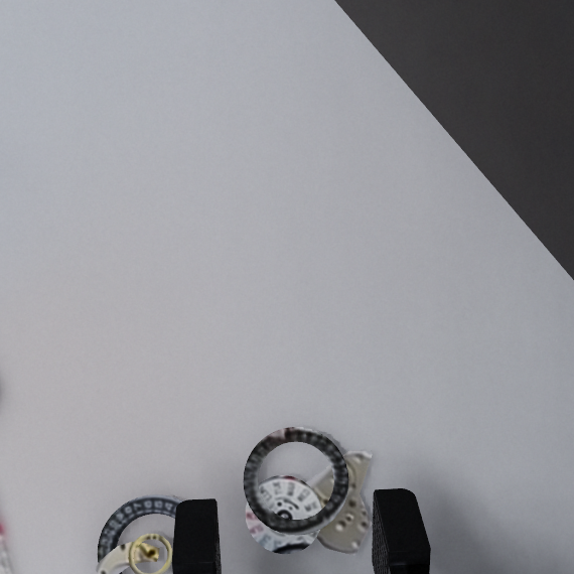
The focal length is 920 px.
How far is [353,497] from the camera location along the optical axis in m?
0.206

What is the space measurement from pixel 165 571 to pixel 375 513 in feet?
0.177

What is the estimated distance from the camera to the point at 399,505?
0.177m

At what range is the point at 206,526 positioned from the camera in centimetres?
17.2

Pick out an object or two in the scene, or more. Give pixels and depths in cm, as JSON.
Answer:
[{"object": "black date ring", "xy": [291, 526], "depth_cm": 20.1}, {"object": "balance", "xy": [123, 559], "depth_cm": 20.2}]

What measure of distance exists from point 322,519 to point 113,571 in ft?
0.155

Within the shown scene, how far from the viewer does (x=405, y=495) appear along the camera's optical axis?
17.9 cm

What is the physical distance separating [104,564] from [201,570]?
0.151 feet

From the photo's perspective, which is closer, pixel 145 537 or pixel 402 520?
pixel 402 520

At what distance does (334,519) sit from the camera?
0.206 meters

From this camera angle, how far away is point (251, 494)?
20.3 cm

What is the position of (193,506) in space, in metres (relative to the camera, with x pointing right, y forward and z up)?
(-0.018, 0.178, -0.042)

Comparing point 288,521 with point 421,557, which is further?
point 288,521

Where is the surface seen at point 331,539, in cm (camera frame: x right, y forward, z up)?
(1.0, 20.6, -5.6)

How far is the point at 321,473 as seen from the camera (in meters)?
0.206

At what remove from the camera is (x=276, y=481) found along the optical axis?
0.675 feet

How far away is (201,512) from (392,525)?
1.42 inches
